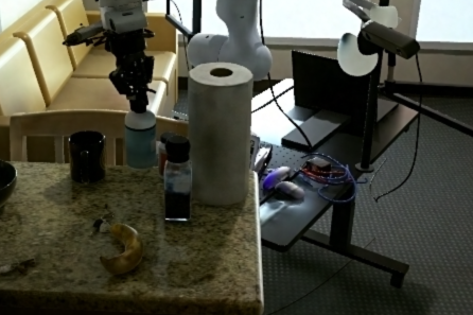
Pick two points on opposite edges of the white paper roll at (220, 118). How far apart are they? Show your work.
Actual size ≈ 31.0 cm
Opposite edges: (220, 62), (220, 205)
Apparent size = 205 - 62 = 143 px
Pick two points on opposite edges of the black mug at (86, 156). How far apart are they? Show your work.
Actual size ≈ 8.3 cm
Opposite edges: (69, 158), (105, 155)
Apparent size = √((105 - 69)² + (158 - 155)²) = 36 px
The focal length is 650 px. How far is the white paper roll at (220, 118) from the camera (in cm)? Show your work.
Depth = focal length · actual size / apparent size = 650 · 31.0 / 143 = 140.9 cm
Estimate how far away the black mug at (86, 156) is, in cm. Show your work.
Depth = focal length · actual size / apparent size = 650 · 8.3 / 36 = 149.9 cm
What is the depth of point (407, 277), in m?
2.79
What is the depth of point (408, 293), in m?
2.69
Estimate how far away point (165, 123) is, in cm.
166.8
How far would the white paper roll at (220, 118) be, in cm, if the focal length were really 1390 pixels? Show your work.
Depth = focal length · actual size / apparent size = 1390 · 31.0 / 143 = 301.3 cm
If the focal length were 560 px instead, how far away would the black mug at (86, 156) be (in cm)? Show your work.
Depth = focal length · actual size / apparent size = 560 · 8.3 / 36 = 129.1 cm
